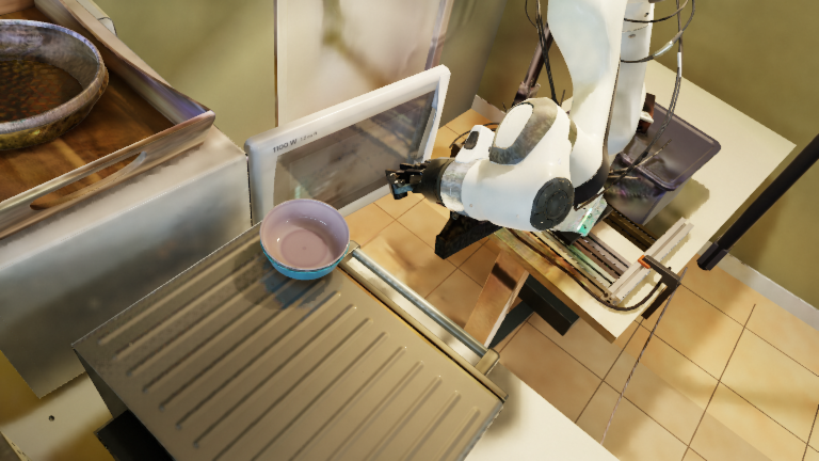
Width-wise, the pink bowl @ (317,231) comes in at 115mm.
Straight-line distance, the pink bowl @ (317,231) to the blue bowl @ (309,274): 88mm.
